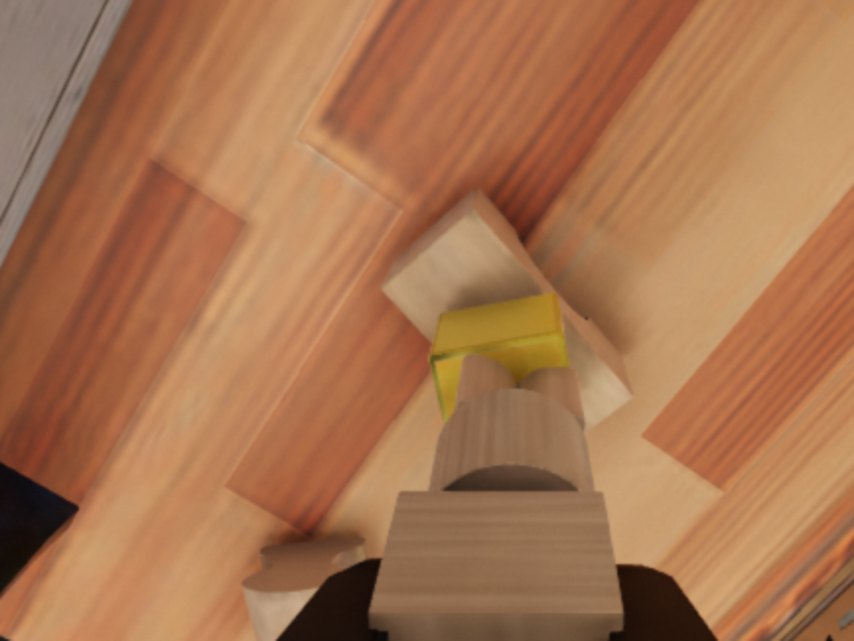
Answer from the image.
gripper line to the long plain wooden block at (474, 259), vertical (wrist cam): 0.03 m up
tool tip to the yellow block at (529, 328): 0.08 m
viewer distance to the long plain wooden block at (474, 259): 0.21 m
